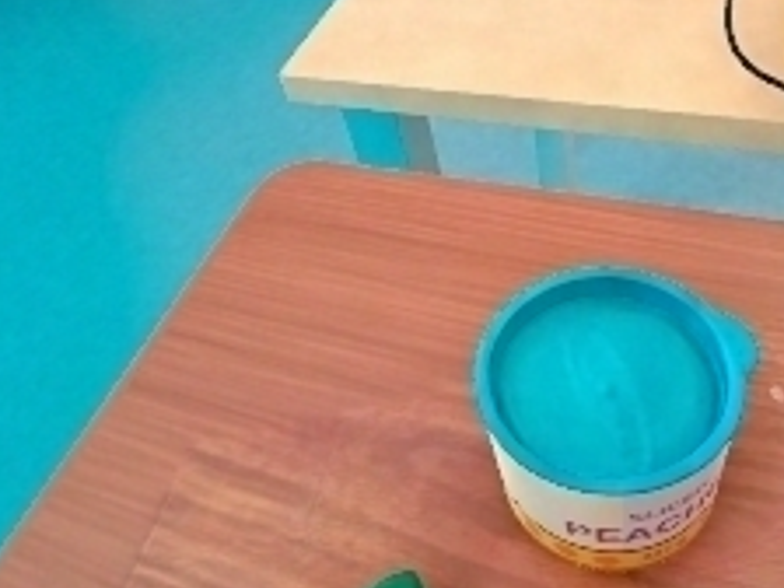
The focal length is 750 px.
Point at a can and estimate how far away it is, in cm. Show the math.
Position in the image: (607, 523)
Edge pixels: (511, 501), (710, 507)
Size in pixels = sqrt((710 - 511)^2 + (507 - 501)^2) = 199 px
True size: about 5.0 cm
Depth = focal length * true size / size in pixels = 750 * 5.0 / 199 = 18.8 cm
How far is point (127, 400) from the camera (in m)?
0.269
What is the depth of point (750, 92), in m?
0.336
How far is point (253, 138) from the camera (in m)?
1.525
